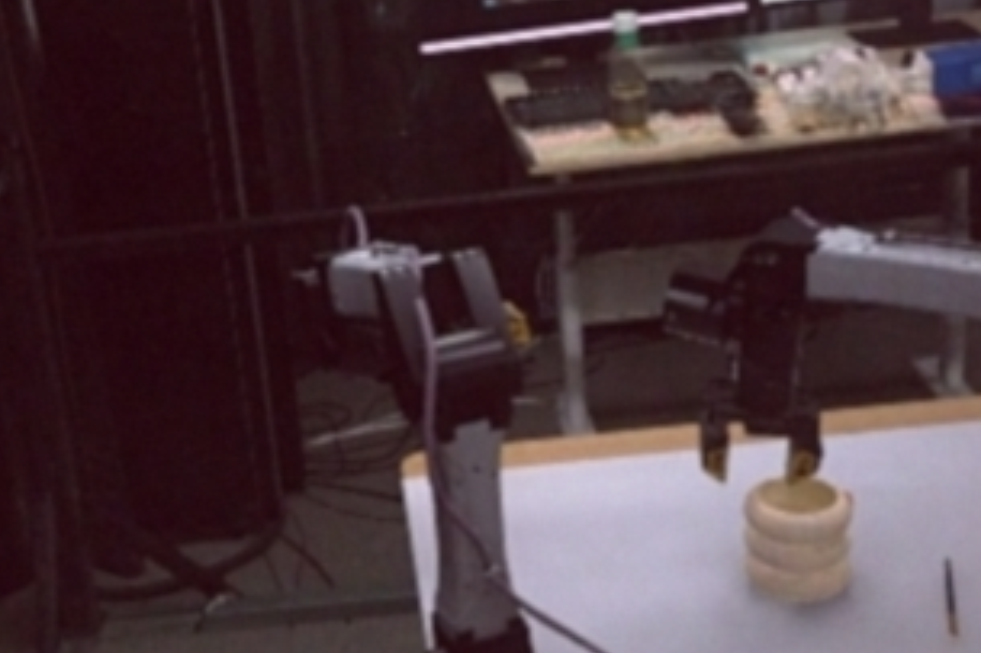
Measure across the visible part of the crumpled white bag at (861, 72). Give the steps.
Real size ≈ 10.4 cm
Edges: (823, 80), (887, 68)
Apparent size = √((887 − 823)² + (80 − 68)²) = 65 px
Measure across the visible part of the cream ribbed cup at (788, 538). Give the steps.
Real size ≈ 10.4 cm
Edges: (742, 538), (851, 538)
Apparent size = 851 − 742 = 109 px
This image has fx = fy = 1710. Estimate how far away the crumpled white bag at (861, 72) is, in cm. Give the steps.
Depth = focal length × real size / apparent size = 1710 × 10.4 / 65 = 273.6 cm
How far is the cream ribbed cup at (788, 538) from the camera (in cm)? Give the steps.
Depth = focal length × real size / apparent size = 1710 × 10.4 / 109 = 163.2 cm
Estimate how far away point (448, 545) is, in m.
1.402
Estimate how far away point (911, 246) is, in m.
1.520
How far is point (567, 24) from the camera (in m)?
3.159
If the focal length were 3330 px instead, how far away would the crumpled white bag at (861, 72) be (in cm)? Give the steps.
Depth = focal length × real size / apparent size = 3330 × 10.4 / 65 = 532.8 cm
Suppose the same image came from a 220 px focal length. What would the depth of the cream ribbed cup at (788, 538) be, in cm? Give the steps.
Depth = focal length × real size / apparent size = 220 × 10.4 / 109 = 21.0 cm
